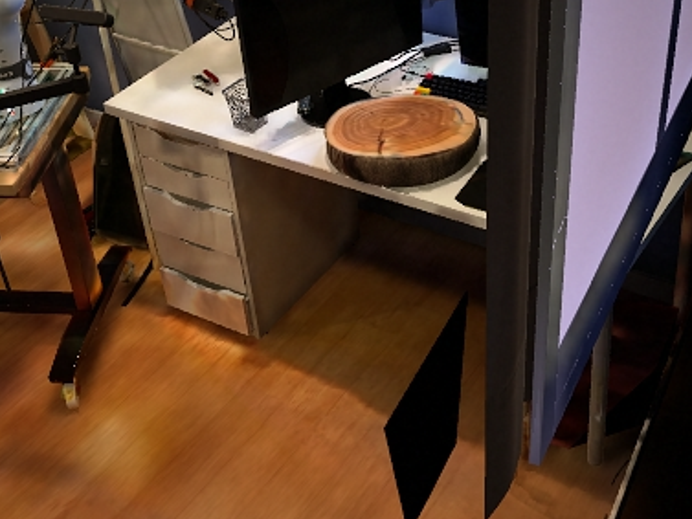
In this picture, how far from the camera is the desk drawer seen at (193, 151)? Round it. ~2.9m.
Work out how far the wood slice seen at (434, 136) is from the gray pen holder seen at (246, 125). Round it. ~0.5m.
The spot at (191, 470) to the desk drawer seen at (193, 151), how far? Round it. ~0.9m.
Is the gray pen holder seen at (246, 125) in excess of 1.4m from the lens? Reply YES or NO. YES.
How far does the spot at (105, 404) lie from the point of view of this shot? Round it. ~3.1m.
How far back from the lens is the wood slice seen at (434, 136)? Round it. ~2.5m.
